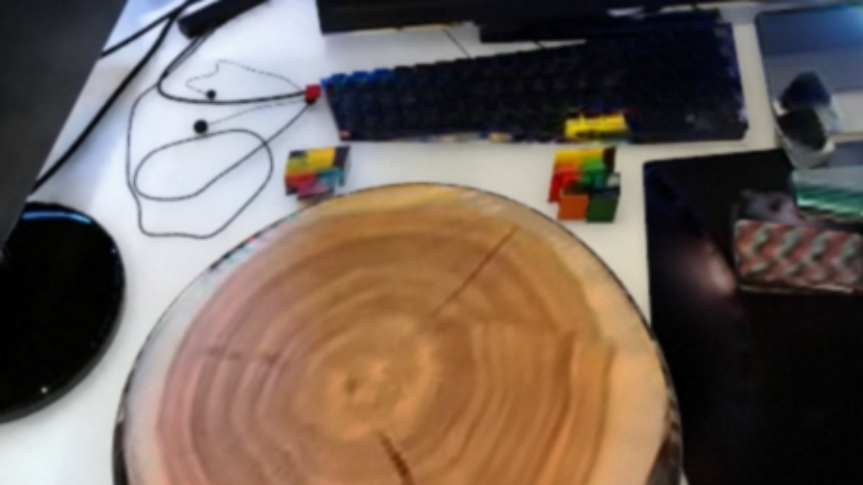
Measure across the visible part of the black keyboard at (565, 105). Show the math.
Physical size: about 38.6 cm
Edge pixels: (338, 135), (742, 83)
Size in pixels = sqrt((742 - 338)^2 + (135 - 83)^2) = 407 px
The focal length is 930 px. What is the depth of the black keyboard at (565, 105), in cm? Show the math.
Depth = focal length * physical size / size in pixels = 930 * 38.6 / 407 = 88.2 cm
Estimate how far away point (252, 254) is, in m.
0.689
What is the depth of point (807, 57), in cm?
91.9
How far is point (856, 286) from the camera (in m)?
0.726
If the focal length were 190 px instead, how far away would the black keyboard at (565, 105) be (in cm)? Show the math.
Depth = focal length * physical size / size in pixels = 190 * 38.6 / 407 = 18.0 cm
